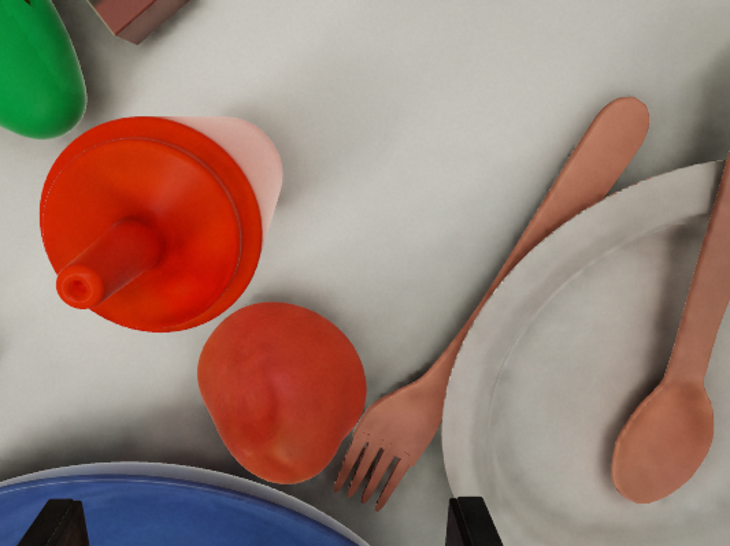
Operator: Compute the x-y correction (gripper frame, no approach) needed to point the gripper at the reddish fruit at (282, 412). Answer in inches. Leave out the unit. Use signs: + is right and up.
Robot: [0.1, 0.5]
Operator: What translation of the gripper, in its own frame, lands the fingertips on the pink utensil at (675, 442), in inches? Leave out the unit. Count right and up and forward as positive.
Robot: [5.9, -1.2, 2.7]
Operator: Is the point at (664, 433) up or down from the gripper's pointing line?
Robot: down
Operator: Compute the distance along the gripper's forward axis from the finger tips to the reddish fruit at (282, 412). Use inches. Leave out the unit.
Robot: 0.9
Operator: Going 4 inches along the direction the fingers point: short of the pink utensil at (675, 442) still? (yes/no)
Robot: no
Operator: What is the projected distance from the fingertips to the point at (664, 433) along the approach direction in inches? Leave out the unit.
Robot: 2.7
